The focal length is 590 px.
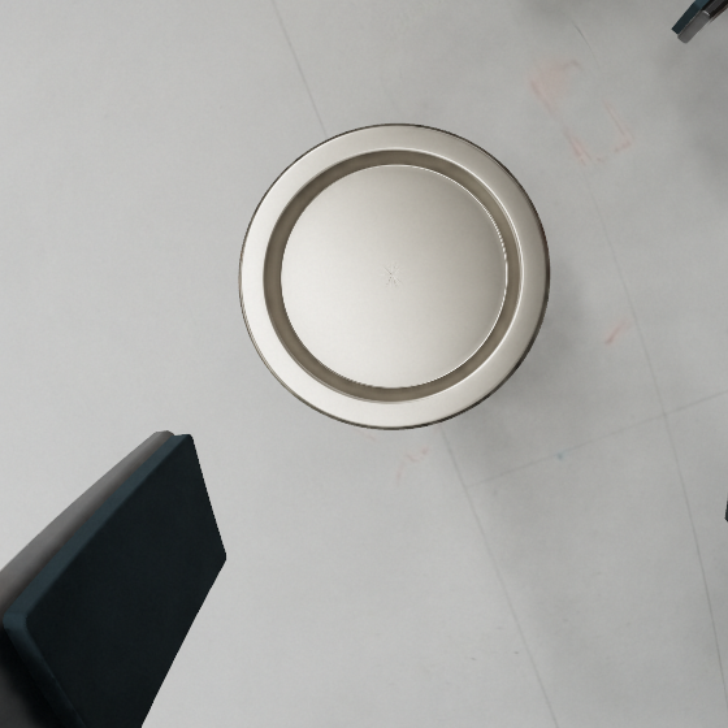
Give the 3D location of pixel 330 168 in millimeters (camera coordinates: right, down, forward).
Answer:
(-9, -44, 129)

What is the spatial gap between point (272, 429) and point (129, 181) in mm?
131

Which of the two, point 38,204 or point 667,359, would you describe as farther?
point 38,204

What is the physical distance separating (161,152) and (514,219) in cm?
18.2

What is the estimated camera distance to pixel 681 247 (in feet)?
0.71

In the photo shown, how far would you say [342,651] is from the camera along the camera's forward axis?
254 millimetres

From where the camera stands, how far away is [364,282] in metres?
0.13

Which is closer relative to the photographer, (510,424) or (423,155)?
(423,155)

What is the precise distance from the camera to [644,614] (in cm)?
23.3

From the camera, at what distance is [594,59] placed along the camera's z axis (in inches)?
8.47

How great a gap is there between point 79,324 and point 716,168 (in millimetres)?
290

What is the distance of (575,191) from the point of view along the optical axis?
0.728ft

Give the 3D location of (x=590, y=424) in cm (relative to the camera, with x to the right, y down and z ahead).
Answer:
(9.4, 2.4, 23.0)

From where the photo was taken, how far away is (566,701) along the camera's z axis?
243 mm

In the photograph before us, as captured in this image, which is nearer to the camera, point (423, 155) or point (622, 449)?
point (423, 155)

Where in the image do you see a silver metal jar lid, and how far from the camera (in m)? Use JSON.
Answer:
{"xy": [351, 241], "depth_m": 0.133}

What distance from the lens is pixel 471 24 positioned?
221 millimetres

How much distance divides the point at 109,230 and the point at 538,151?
0.19 meters
